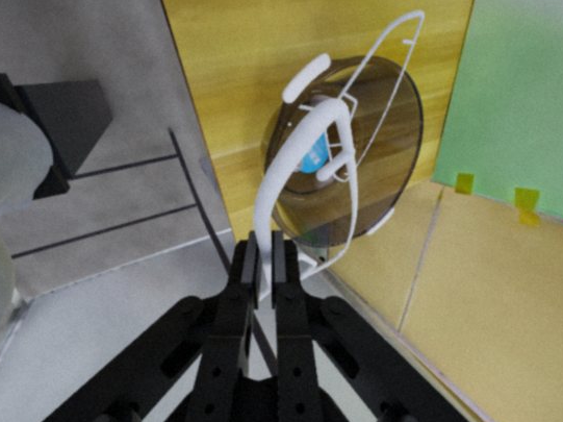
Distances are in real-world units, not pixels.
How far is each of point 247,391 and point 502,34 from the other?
901 millimetres

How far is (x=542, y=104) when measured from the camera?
0.595 meters

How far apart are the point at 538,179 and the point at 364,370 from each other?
87.7 centimetres

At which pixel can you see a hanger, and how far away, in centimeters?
[298, 150], 6.7 centimeters

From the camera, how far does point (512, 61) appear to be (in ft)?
1.993

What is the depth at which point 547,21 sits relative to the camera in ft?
1.775

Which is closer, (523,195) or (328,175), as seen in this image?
(328,175)

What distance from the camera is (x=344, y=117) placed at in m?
0.070

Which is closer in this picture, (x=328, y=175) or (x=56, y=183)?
(x=328, y=175)

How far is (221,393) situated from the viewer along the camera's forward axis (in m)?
0.069

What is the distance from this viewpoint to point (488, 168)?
73.1 centimetres

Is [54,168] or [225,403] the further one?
[54,168]

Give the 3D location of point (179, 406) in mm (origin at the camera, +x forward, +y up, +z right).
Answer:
(72, -60, -31)

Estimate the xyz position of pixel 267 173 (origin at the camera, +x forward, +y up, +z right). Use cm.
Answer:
(7.3, 1.1, -0.4)

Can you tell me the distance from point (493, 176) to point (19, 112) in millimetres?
1068

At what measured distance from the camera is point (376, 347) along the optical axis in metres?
0.085

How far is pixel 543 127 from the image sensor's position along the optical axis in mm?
608

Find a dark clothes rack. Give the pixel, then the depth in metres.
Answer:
(223, 259), 0.611 metres
